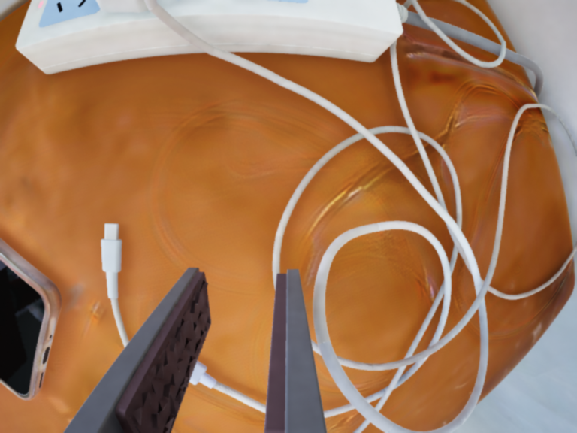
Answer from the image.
From the camera's viewpoint, is the white charging cable seen at <379, 420> closer in than the charging cable plug seen at <111, 250>?
a) No
b) Yes
b) Yes
How far do you reckon the charging cable plug seen at <111, 250> is from the white charging cable seen at <379, 420>?
a) 12.0 centimetres
b) 7.6 centimetres
a) 12.0 centimetres
Is point <60, 49> nearer than 5.6 centimetres to the camera or not?
a) No
b) Yes
a) No
What's the distance to point <26, 383> from the camera position?
a) 17.6 centimetres
b) 2.5 centimetres
c) 9.2 centimetres
d) 4.8 centimetres
c) 9.2 centimetres
Any idea how far point <25, 389> is from point <113, 11>?
a) 18.8 centimetres
b) 35.1 centimetres
a) 18.8 centimetres
What's the depth to point <201, 321>?
a) 17.1 centimetres
b) 11.4 centimetres
c) 5.1 centimetres
d) 7.6 centimetres
d) 7.6 centimetres
Which would the camera see as farther away: point <113, 11> or point <255, 41>?
a) point <255, 41>
b) point <113, 11>
a) point <255, 41>
Tell me if point <25, 389> is beyond 3.8 centimetres from the camera.
a) Yes
b) No
a) Yes
